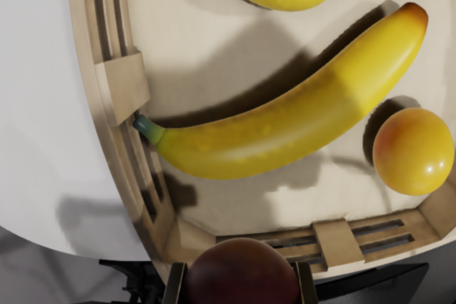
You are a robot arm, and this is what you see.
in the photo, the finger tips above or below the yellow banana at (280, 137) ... Below.
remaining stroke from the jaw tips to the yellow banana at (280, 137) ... 3.6 cm.
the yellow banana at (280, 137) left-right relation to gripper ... Right.
